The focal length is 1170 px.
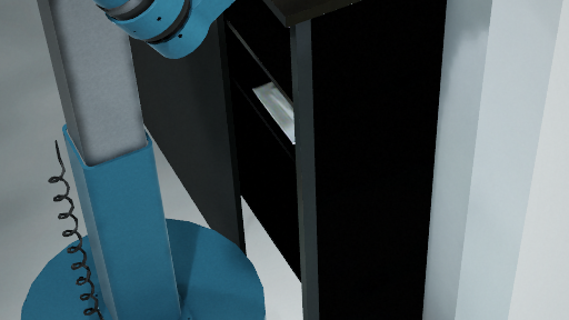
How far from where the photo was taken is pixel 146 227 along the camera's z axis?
2.378 m

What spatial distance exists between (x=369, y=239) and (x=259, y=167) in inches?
18.83

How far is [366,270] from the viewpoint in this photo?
103.47 inches

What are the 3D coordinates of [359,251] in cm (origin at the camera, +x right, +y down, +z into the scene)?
(16.4, 20.1, 256.8)

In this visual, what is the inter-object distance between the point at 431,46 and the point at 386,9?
168 millimetres

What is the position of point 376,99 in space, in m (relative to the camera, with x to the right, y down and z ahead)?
(0.177, -0.117, 2.262)

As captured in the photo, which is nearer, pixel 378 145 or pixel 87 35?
pixel 87 35

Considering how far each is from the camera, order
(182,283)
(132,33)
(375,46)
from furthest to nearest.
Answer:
1. (182,283)
2. (375,46)
3. (132,33)

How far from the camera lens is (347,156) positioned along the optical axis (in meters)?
2.332

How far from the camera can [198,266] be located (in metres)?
2.748

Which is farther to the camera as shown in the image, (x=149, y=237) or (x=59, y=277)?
(x=59, y=277)

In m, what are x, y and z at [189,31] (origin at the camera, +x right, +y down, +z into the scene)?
(-0.130, -0.175, 1.604)

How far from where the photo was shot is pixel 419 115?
2.357 meters

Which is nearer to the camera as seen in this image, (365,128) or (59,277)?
(365,128)

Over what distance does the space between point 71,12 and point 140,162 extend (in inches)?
15.47

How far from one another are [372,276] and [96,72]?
0.896m

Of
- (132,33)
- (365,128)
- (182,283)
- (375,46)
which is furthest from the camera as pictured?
(182,283)

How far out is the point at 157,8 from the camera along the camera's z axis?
1.542m

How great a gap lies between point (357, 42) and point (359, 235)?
544 millimetres

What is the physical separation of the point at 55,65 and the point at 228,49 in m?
0.606

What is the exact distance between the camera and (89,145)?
7.126ft

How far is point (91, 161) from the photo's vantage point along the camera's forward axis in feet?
7.228

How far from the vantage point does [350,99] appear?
2.226 m
